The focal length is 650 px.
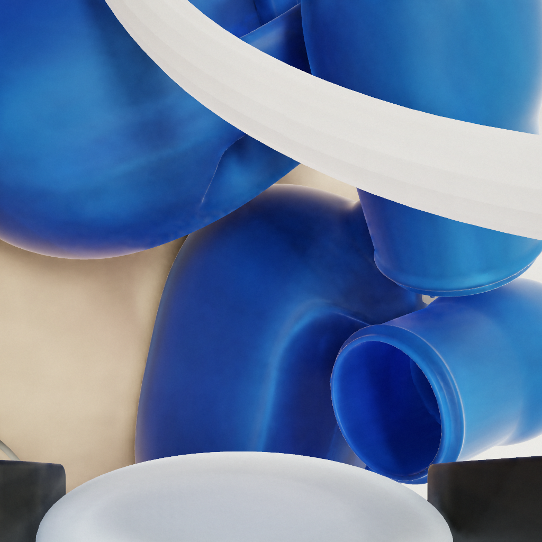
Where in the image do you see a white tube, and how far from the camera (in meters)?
(421,153), 0.103 meters

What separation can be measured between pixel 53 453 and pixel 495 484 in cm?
28.7

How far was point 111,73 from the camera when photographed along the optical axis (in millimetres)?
195

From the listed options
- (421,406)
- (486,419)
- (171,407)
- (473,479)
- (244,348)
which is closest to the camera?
(473,479)

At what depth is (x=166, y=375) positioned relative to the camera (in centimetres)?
32.5

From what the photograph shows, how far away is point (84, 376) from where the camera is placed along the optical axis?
0.33m

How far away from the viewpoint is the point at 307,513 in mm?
100

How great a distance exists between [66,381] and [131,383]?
1.48 inches

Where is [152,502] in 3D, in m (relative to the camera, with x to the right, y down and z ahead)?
(-0.019, 0.036, 0.102)

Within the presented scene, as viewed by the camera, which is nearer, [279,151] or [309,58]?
[279,151]

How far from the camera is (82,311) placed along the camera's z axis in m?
0.32

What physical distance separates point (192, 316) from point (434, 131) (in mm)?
228

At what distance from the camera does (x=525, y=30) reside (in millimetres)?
164

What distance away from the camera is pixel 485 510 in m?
0.09

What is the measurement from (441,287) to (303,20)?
0.09 m

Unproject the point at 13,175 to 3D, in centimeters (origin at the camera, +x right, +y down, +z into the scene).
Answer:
(-8.3, -3.1, 20.9)

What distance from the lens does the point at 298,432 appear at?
31.0cm

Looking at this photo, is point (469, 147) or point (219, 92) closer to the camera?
point (469, 147)
